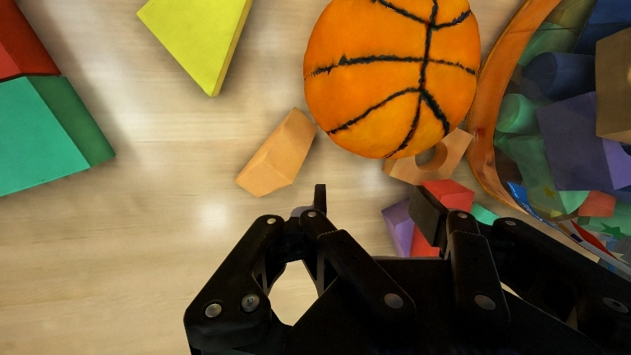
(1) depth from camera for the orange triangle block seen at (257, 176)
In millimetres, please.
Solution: I'd estimate 239 mm.
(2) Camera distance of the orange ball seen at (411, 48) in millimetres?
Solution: 151 mm.
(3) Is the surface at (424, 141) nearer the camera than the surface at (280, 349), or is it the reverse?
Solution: The surface at (280, 349) is closer to the camera.
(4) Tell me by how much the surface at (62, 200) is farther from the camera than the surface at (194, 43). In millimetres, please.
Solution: 55 mm farther.
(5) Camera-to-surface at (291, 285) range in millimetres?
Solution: The depth is 339 mm.
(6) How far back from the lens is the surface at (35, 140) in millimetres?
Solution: Its depth is about 194 mm.
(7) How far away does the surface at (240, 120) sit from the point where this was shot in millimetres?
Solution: 251 mm.
